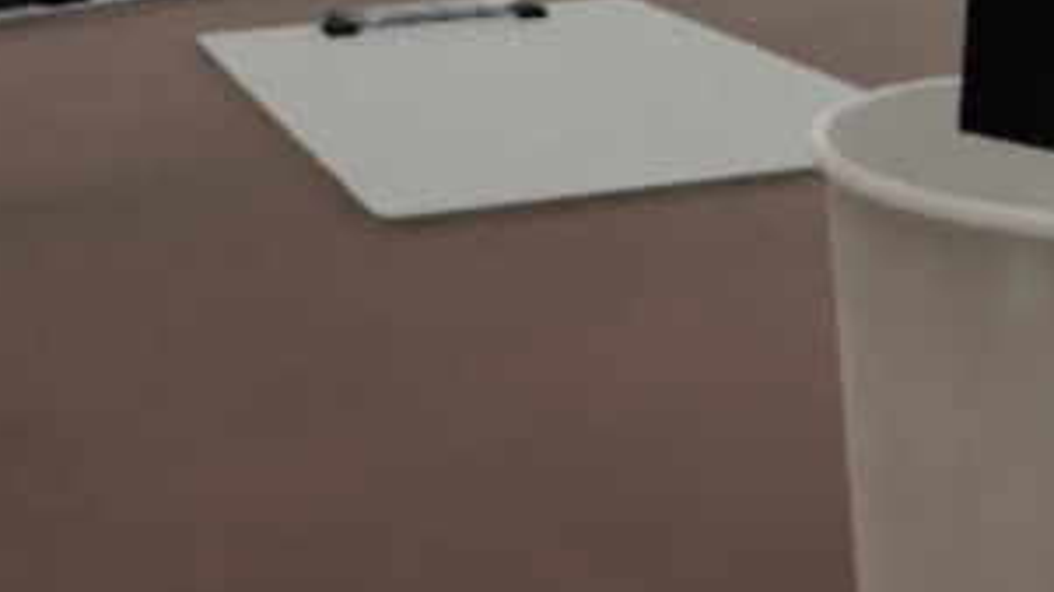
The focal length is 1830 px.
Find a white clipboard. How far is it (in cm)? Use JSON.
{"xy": [519, 124], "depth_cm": 67.1}
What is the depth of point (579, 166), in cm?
61.3
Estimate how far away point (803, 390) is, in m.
0.433
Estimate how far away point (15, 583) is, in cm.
35.6
